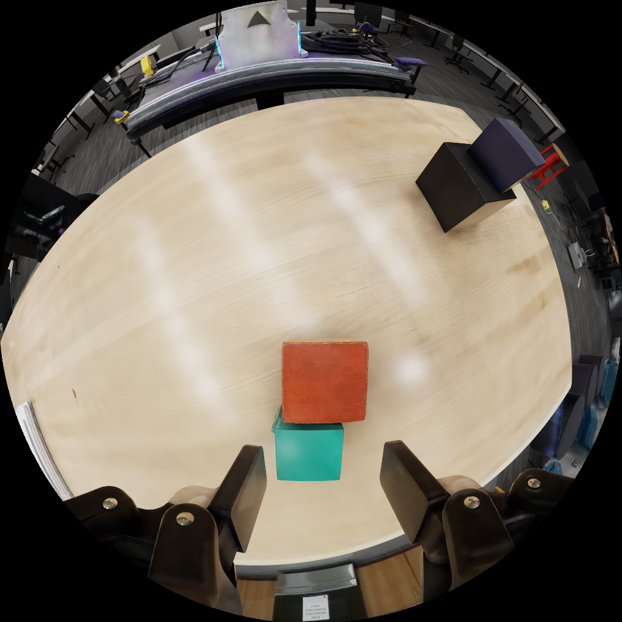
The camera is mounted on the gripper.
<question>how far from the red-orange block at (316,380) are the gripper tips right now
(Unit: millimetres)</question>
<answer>about 52 millimetres</answer>
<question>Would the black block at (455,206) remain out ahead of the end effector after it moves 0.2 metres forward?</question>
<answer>nope</answer>
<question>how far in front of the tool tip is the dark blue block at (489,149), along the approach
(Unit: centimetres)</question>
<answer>about 1.2 centimetres</answer>
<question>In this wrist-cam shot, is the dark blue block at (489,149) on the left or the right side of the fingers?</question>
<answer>right</answer>
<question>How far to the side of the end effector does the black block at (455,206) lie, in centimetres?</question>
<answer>right 12.8 centimetres</answer>
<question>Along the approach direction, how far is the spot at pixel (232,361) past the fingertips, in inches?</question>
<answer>about 3.8 inches</answer>
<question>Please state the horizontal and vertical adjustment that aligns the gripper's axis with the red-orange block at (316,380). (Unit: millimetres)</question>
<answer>left 2 millimetres and up 23 millimetres</answer>
